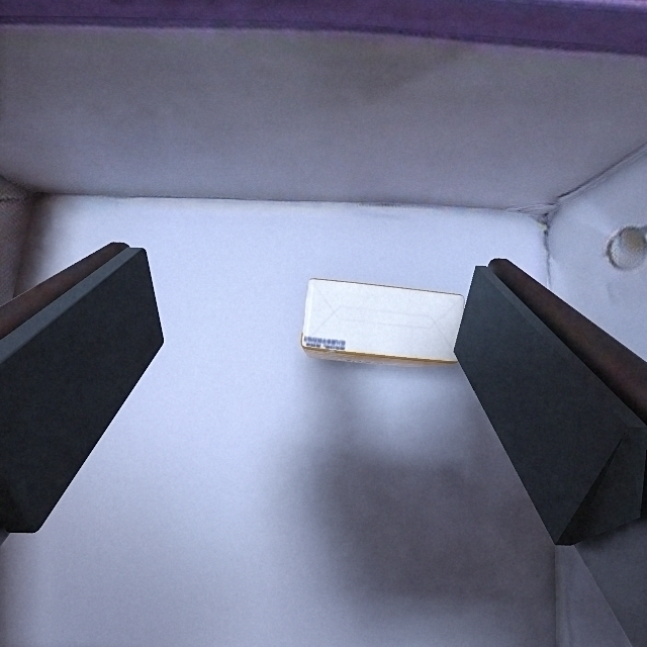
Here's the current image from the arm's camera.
Please state the horizontal and vertical adjustment that aligns the gripper's axis with the white rectangular pack.

1.1 cm to the right and 2.6 cm down

Please state the horizontal and vertical adjustment that aligns the gripper's axis with pixel (x=609, y=13).

7.3 cm to the right and 5.5 cm up

Please state the horizontal and vertical adjustment that aligns the gripper's axis with pixel (x=201, y=430).

5.7 cm to the left and 10.3 cm down

